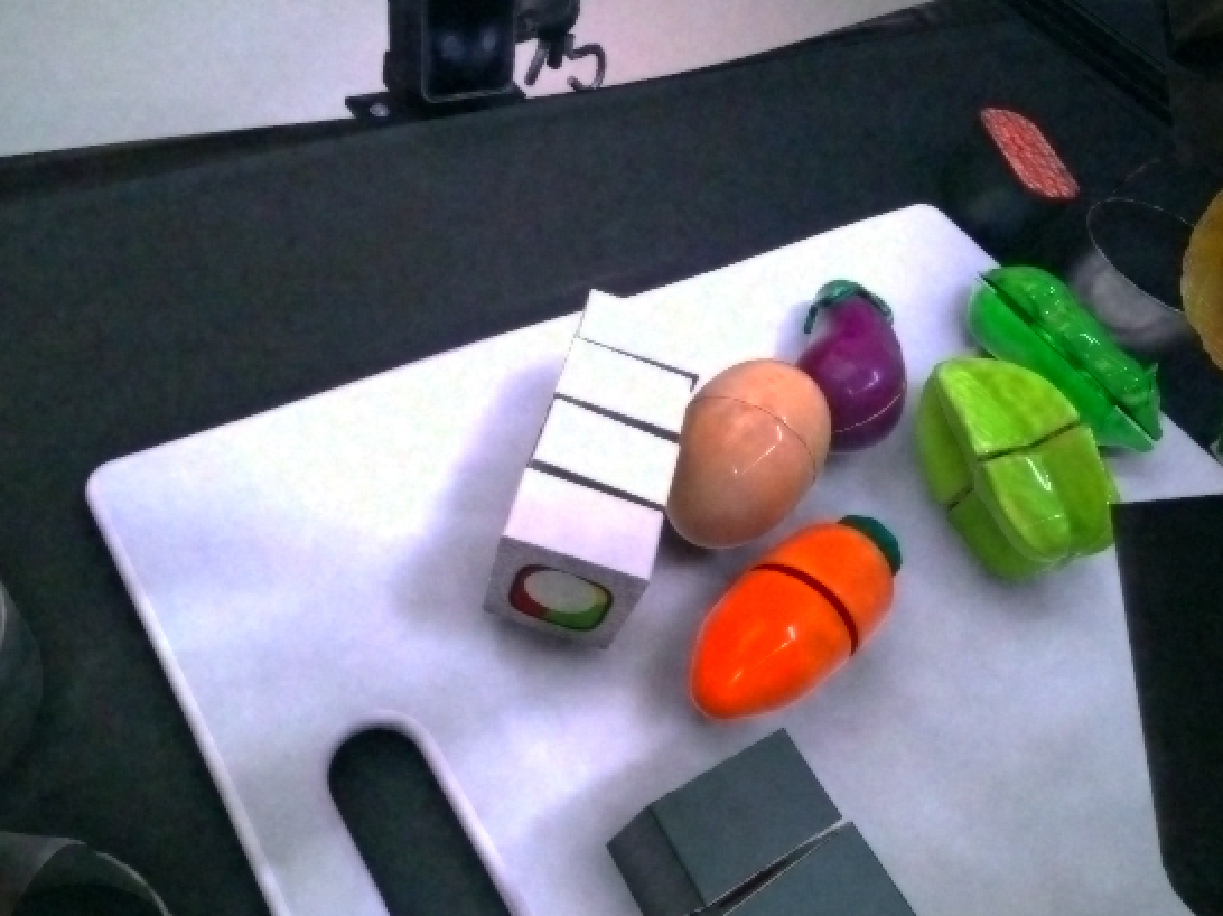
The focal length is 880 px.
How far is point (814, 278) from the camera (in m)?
0.344
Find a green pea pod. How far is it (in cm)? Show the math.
Pixel: (1105, 375)
Edges: (1001, 269), (1160, 406)
Apparent size = √((1160 - 1001)² + (406 - 269)²) = 210 px
Physical size ≈ 7.3 cm
Depth = focal length · physical size / apparent size = 880 · 7.3 / 210 = 30.6 cm
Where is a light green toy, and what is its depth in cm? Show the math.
Pixel: (1015, 505)
Edges: (965, 541), (1110, 479)
Apparent size = √((1110 - 965)² + (541 - 479)²) = 158 px
Physical size ≈ 4.5 cm
Depth = focal length · physical size / apparent size = 880 · 4.5 / 158 = 25.1 cm
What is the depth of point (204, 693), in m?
0.203
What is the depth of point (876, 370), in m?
0.266
